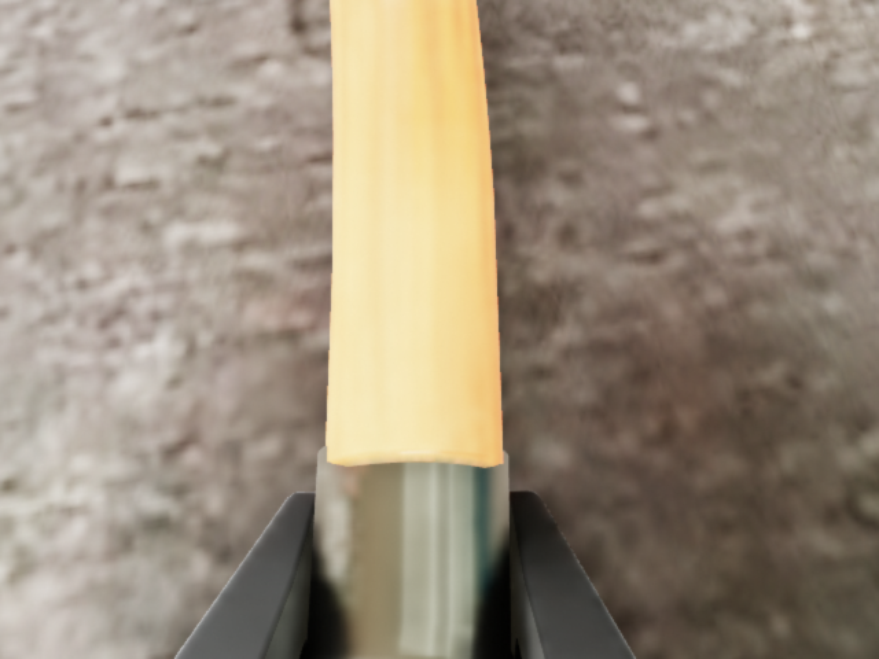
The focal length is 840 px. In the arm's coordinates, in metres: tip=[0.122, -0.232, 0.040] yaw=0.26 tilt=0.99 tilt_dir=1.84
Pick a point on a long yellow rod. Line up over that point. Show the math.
Long yellow rod: at (431, 81)
Going straight down, the gripper lands at: (419, 537)
Offset right in the image ≈ 0.002 m
Offset up in the image ≈ 0.043 m
Image right, in the arm's axes = (cos(yaw), sin(yaw)) = (cos(0.26), sin(0.26)) = (0.966, 0.257)
Image up, in the arm's axes = (-sin(yaw), cos(yaw)) = (-0.257, 0.966)
Move = offset right · image right + offset up · image up = 0.002 · (0.966, 0.257) + 0.043 · (-0.257, 0.966) = (-0.009, 0.042) m
Goal = tip + move = (0.122, -0.232) + (-0.009, 0.042) = (0.113, -0.190) m
Distance to move = √((-0.009)² + 0.042²) = 0.043 m
Lined up to begin with (within 0.02 m)? 0.043 ≥ 0.02, so no
